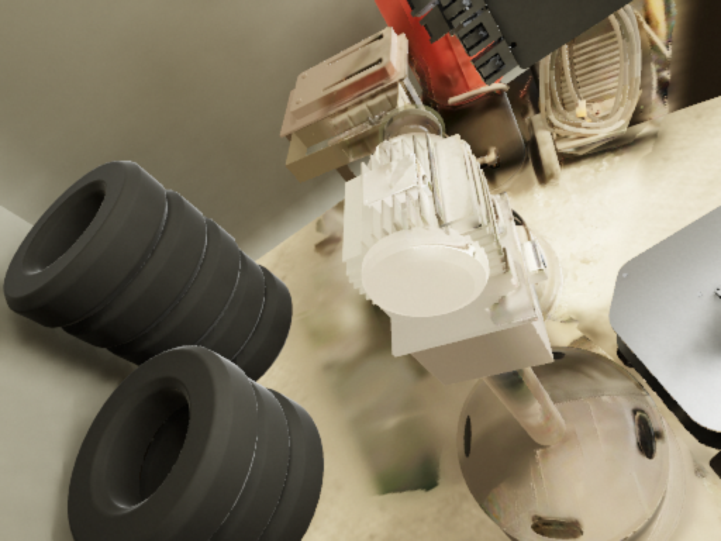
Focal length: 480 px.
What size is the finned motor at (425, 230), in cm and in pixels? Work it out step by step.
True span ≈ 28.1 cm
Opposite edges: (401, 135), (454, 342)
Apparent span = √((454 − 401)² + (342 − 135)²) = 214 px
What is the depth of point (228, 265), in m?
2.149
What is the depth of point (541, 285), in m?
1.774
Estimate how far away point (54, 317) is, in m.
1.801
